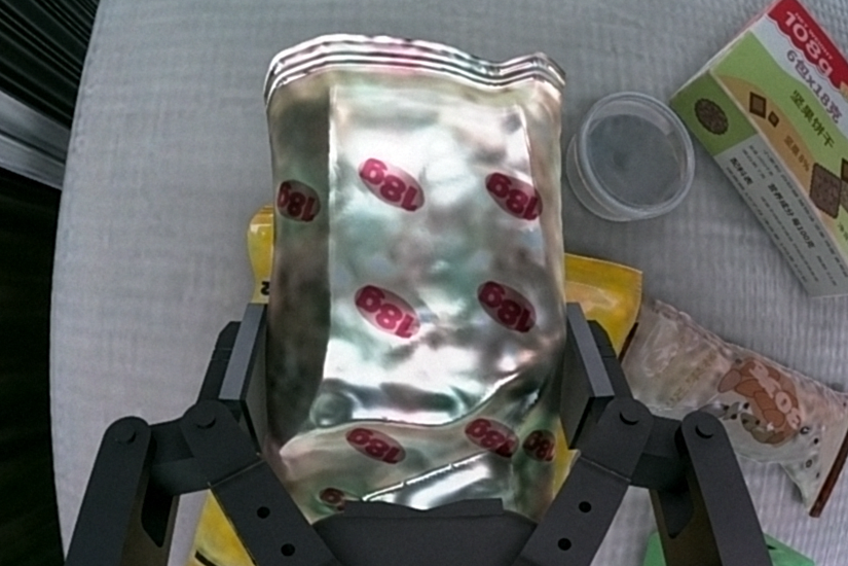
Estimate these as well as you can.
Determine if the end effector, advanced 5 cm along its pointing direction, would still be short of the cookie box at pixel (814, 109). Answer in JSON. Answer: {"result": true}
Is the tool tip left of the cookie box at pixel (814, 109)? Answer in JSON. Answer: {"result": true}
